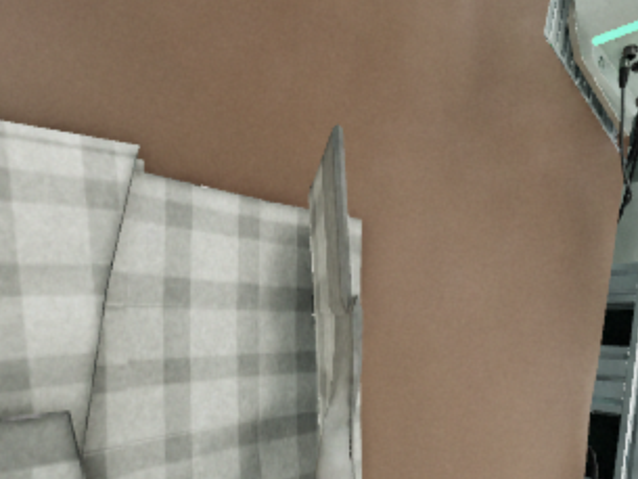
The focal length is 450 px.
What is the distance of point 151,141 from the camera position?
26.0 cm

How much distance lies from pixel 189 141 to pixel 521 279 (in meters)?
0.353

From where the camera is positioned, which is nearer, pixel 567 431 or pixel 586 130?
pixel 567 431

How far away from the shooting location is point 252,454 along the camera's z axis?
0.821 ft

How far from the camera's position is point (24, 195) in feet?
0.706

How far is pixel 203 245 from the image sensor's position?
0.850ft

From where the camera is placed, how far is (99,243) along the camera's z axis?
22.7cm

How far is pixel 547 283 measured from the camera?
0.484 metres

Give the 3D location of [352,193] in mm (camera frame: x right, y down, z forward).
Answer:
(28, -28, 333)

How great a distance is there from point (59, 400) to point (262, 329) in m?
0.105

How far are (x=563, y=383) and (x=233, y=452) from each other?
42.5 centimetres

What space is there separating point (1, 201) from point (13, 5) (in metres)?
0.089

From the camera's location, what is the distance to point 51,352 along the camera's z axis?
0.679 ft

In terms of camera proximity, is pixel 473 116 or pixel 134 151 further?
pixel 473 116

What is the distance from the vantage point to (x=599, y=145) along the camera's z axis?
60.6cm

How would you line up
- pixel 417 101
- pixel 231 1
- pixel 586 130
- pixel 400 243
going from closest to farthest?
pixel 231 1 → pixel 400 243 → pixel 417 101 → pixel 586 130

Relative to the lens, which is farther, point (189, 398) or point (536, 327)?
point (536, 327)

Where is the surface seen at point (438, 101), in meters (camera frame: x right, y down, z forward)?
(0.109, -0.113, 0.405)

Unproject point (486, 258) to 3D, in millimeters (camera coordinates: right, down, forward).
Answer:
(167, 22, 420)

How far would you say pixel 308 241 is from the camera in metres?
0.294

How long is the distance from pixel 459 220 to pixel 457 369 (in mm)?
135

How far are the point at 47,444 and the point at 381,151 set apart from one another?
0.278m

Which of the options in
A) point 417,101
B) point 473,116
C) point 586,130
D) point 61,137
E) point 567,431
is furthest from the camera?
point 586,130
